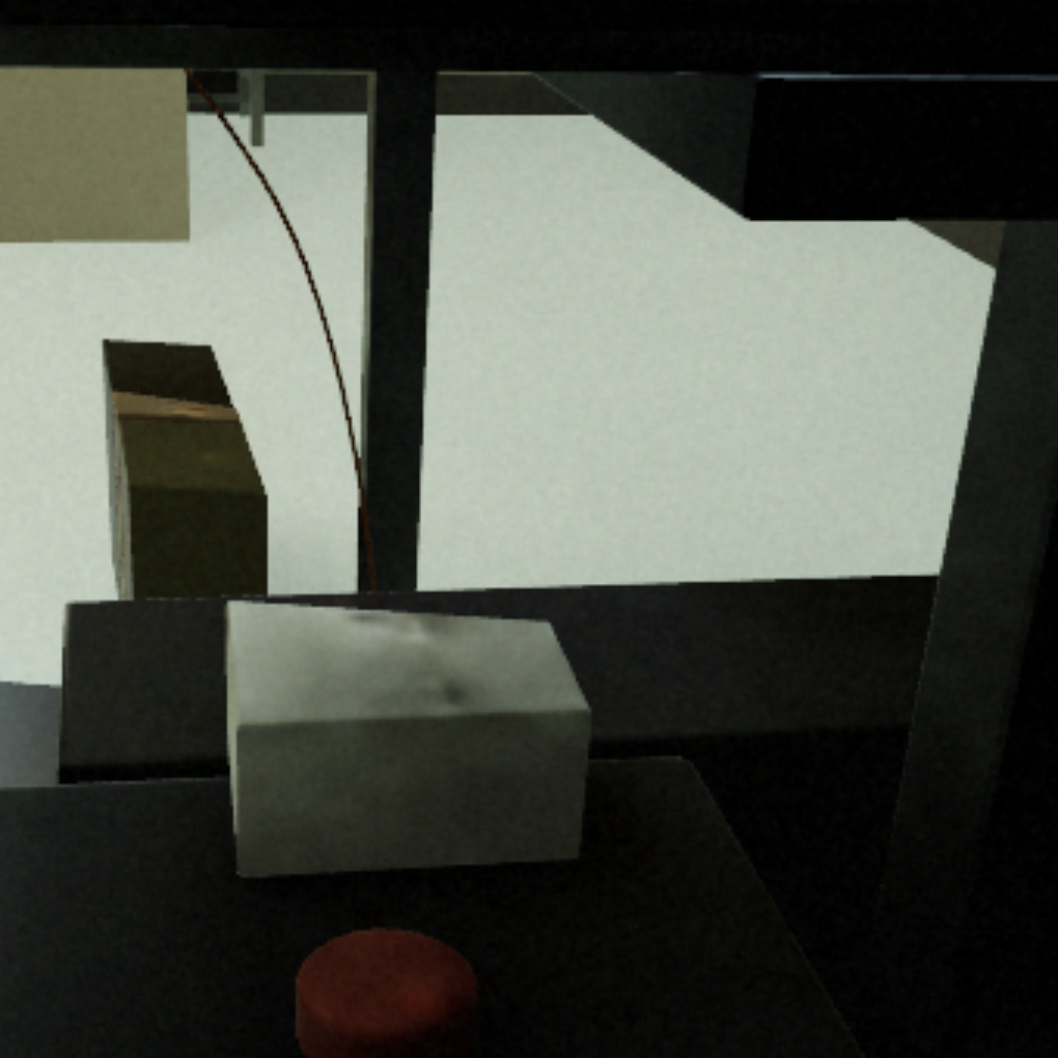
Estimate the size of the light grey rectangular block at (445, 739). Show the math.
Real size ≈ 10.9 cm
Endpoints: (227, 739), (591, 739)
Size in pixels = 591 - 227 = 364 px
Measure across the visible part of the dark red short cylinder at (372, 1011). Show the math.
Real size ≈ 4.6 cm
Endpoints: (295, 1011), (475, 1011)
Size in pixels = 475 - 295 = 180 px
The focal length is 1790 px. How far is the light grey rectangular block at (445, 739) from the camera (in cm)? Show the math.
Depth = focal length × real size / size in pixels = 1790 × 10.9 / 364 = 53.6 cm
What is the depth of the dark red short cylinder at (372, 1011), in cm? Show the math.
Depth = focal length × real size / size in pixels = 1790 × 4.6 / 180 = 45.7 cm
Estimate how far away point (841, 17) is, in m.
0.335
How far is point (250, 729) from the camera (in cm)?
52.1
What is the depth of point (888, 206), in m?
0.342
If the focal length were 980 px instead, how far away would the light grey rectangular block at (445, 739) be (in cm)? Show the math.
Depth = focal length × real size / size in pixels = 980 × 10.9 / 364 = 29.3 cm
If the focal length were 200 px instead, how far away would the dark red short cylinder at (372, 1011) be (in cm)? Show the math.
Depth = focal length × real size / size in pixels = 200 × 4.6 / 180 = 5.1 cm
